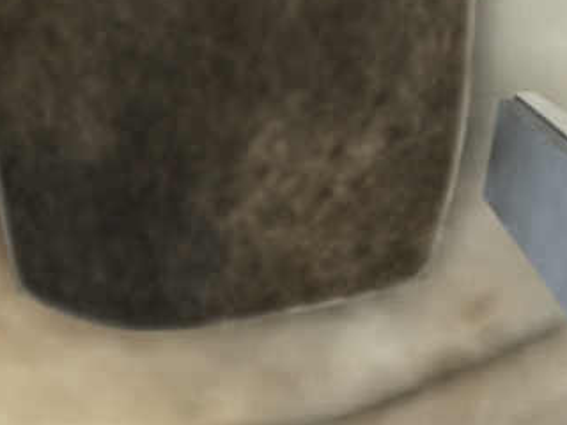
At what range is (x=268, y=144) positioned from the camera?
4.12 inches

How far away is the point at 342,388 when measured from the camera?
15.9 cm

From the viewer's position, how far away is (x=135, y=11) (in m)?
0.09

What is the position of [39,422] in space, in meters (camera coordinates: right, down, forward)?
(-0.073, 0.067, 0.166)

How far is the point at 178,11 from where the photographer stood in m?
0.09

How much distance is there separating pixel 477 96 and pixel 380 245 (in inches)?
1.47

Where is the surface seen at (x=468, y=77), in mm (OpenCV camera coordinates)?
(36, -25, 109)

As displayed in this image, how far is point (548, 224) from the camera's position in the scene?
0.07 metres

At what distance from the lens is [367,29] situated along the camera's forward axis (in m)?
0.09

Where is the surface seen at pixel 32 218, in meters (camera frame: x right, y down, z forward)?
(-0.053, 0.002, 0.119)

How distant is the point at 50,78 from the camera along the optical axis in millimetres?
104

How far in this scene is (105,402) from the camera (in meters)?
0.16

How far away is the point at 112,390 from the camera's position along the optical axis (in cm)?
15.8
